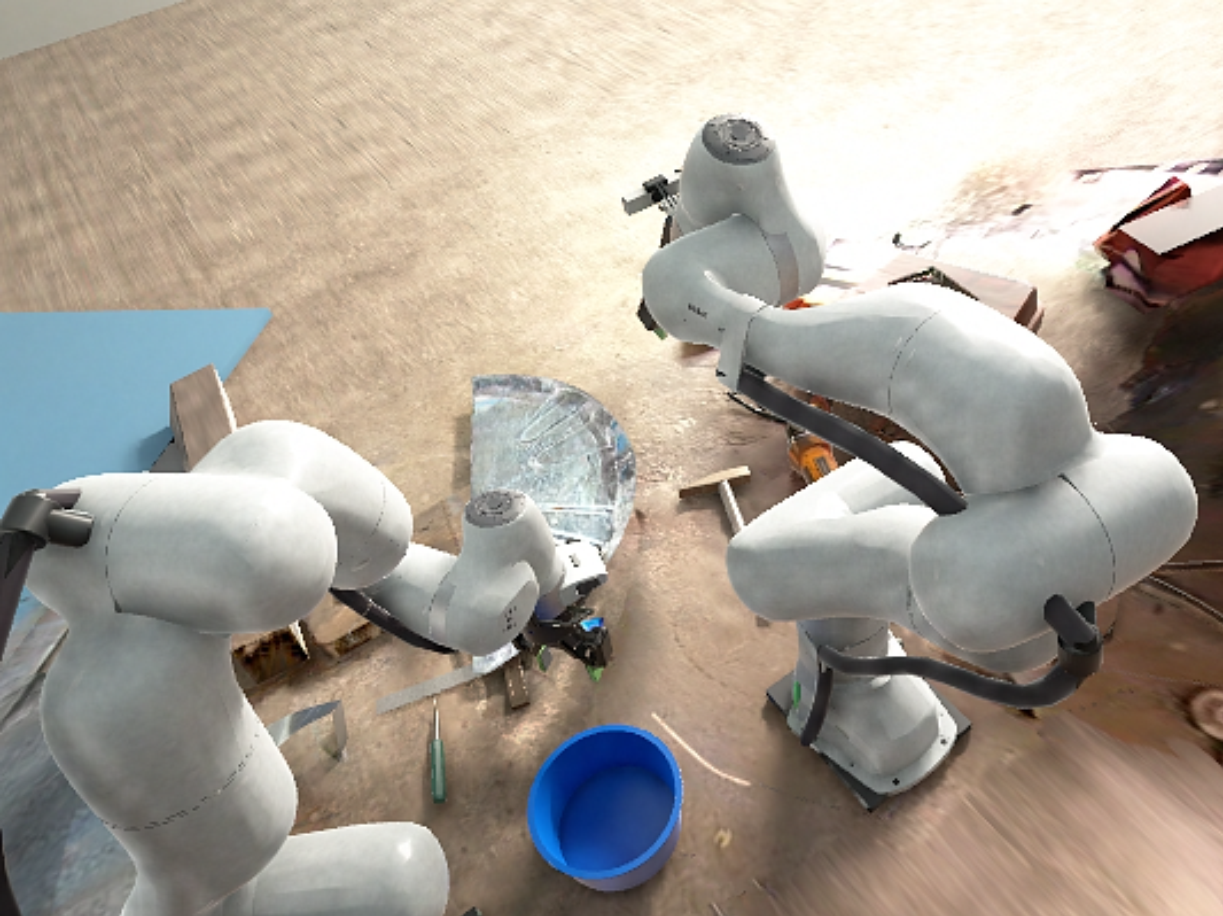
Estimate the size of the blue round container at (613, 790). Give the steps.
True size ≈ 18.1 cm
Edges: (527, 808), (681, 808)
Size in pixels = 681 − 527 = 154 px
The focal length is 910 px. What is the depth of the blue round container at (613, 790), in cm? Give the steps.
Depth = focal length × true size ÷ size in pixels = 910 × 18.1 ÷ 154 = 107.0 cm
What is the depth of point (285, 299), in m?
2.005
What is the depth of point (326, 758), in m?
1.229
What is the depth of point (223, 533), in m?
0.578
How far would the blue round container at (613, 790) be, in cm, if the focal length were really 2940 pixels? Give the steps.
Depth = focal length × true size ÷ size in pixels = 2940 × 18.1 ÷ 154 = 345.5 cm
